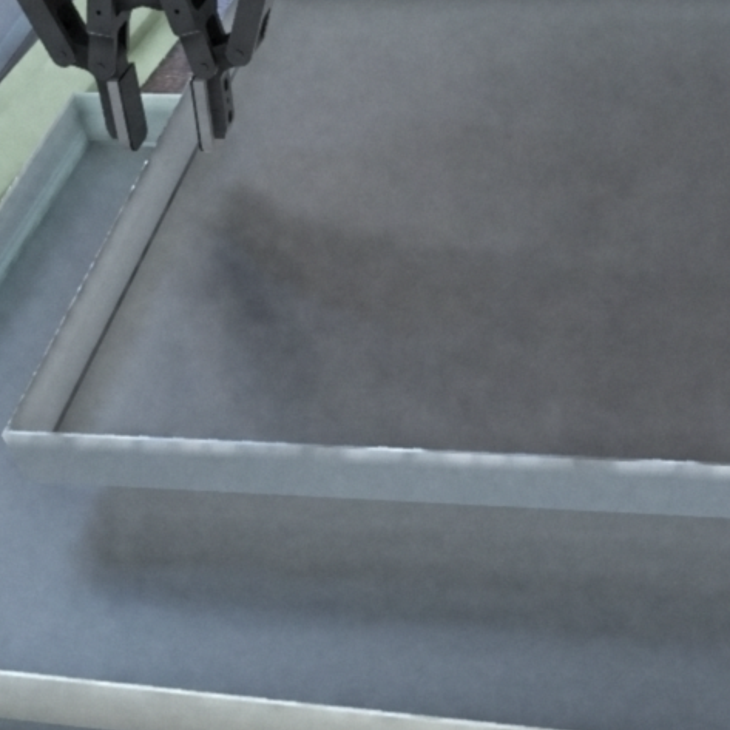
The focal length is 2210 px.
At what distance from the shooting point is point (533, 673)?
0.819 metres

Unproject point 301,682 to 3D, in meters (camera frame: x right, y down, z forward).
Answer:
(-0.024, 0.120, 0.831)

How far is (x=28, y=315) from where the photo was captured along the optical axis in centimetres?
104.8

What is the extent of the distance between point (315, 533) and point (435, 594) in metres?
0.065

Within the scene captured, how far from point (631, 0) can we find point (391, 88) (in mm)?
137

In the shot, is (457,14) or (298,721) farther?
(457,14)

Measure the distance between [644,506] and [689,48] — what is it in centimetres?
34.0

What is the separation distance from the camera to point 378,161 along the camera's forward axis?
3.465 feet

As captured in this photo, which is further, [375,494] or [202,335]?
[202,335]

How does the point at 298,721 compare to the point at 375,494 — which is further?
the point at 375,494

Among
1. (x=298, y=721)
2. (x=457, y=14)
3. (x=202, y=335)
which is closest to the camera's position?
(x=298, y=721)

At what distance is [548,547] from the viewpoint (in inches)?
34.36

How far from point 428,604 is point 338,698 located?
5.8 cm

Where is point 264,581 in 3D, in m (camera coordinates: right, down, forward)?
(-0.040, 0.086, 0.879)

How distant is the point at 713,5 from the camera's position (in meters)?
1.126

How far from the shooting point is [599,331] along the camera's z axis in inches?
36.60

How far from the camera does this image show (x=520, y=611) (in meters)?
0.846

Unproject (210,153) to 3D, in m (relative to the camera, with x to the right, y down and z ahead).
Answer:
(-0.075, -0.103, 1.083)

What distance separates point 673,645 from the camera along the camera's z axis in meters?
0.821

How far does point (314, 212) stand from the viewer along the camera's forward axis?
3.379 feet

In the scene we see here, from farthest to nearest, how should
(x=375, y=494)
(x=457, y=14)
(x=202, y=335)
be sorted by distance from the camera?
(x=457, y=14)
(x=202, y=335)
(x=375, y=494)

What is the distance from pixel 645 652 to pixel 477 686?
6.4 centimetres

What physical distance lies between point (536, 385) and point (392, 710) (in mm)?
163
